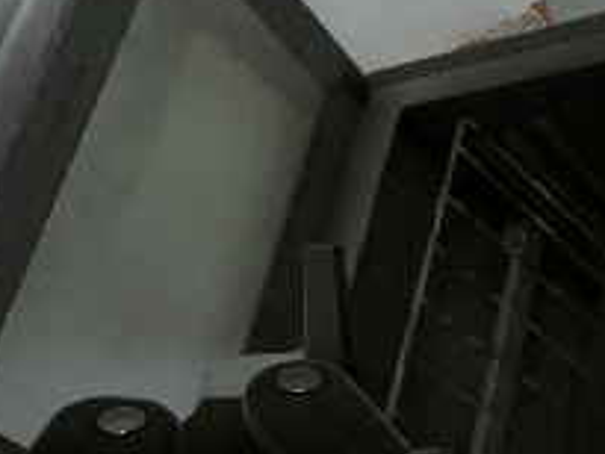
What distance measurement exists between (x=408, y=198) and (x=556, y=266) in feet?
0.43

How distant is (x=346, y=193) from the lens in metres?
0.58

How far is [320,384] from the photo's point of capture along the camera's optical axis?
12.1 centimetres

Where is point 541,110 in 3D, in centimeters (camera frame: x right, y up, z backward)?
(11.6, 5.6, -56.6)

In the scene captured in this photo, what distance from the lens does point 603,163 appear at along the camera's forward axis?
1.933 ft

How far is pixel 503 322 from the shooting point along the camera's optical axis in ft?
2.05

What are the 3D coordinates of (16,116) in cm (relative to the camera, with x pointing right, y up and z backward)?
(-12.1, 4.6, -49.4)

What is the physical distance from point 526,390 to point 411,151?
0.15 m

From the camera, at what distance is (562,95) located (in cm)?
55.2

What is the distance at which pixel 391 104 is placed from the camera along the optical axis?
600mm

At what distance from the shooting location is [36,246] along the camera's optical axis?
0.43 meters

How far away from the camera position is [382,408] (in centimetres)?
56.5

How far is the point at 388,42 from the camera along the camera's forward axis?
678 mm

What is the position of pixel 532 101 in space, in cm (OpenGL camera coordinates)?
(11.1, 6.0, -56.2)
